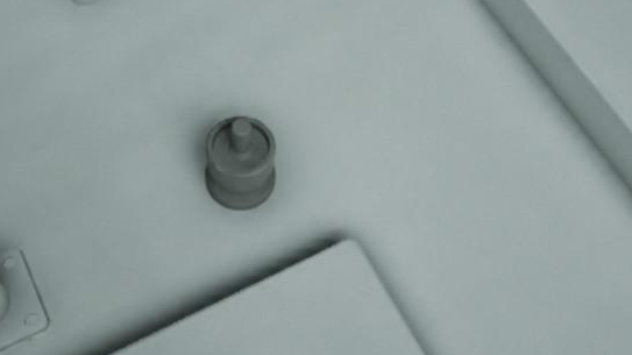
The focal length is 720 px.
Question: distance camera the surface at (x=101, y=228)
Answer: 0.144 m

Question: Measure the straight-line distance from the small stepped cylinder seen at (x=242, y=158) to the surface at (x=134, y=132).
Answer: 0.030 m

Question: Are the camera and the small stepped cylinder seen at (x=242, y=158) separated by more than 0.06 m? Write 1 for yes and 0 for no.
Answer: 1

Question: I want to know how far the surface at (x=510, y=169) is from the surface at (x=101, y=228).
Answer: 0.088 m

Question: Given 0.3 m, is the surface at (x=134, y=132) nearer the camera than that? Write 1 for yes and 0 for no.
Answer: 1

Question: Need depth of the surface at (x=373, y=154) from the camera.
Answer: 0.158 m

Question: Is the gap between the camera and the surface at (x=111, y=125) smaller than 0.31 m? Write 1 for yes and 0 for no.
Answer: 1

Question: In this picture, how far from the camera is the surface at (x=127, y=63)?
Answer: 0.162 m

